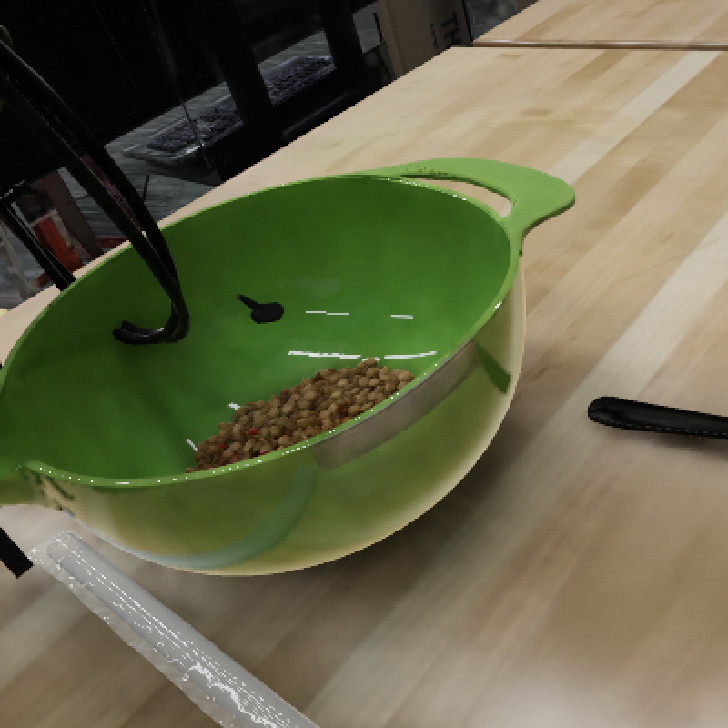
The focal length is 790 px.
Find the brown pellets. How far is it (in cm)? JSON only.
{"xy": [328, 381], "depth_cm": 36.2}
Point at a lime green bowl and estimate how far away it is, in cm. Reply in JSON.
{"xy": [53, 444], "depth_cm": 28.4}
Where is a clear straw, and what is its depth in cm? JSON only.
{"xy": [177, 645], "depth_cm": 26.4}
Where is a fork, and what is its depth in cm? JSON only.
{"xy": [621, 414], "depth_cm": 32.1}
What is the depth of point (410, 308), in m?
0.367
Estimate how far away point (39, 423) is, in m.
0.281
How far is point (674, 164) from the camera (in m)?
0.493
